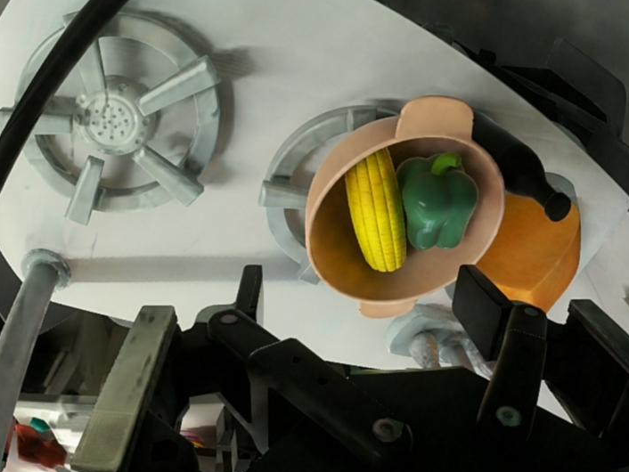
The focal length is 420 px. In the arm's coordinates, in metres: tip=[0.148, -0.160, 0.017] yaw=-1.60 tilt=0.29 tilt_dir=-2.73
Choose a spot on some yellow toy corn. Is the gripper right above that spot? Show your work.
Yellow toy corn: at (363, 191)
Going straight down, the gripper lands at: (318, 180)
Gap right in the picture: about 0.022 m
Gap up in the picture: about 0.001 m
Picture right, in the arm's axes = (cos(yaw), sin(yaw)) = (cos(-1.60), sin(-1.60)) = (-0.029, -1.000)
Picture up, in the arm's axes = (-sin(yaw), cos(yaw)) = (1.000, -0.029)
Move = gap right * picture right + gap up * picture up = 0.022 * (-0.029, -1.000) + 0.001 * (1.000, -0.029) = (0.000, -0.022) m
New position = tip + move = (0.148, -0.160) + (0.000, -0.022) = (0.148, -0.182) m
Distance to move = sqrt(0.000^2 + (-0.022)^2) = 0.022 m
Lined up (within 0.02 m)? 0.022 >= 0.02, so no
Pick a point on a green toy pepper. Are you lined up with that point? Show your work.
Green toy pepper: at (420, 187)
Going straight down, the gripper lands at: (318, 180)
Gap right in the picture: about 0.052 m
Gap up in the picture: about 0.007 m
Picture right, in the arm's axes = (cos(yaw), sin(yaw)) = (cos(-1.60), sin(-1.60)) = (-0.029, -1.000)
Picture up, in the arm's axes = (-sin(yaw), cos(yaw)) = (1.000, -0.029)
Move = gap right * picture right + gap up * picture up = 0.052 * (-0.029, -1.000) + 0.007 * (1.000, -0.029) = (0.005, -0.052) m
New position = tip + move = (0.148, -0.160) + (0.005, -0.052) = (0.153, -0.212) m
Distance to move = sqrt(0.005^2 + (-0.052)^2) = 0.052 m
Lined up (within 0.02 m)? 0.052 >= 0.02, so no
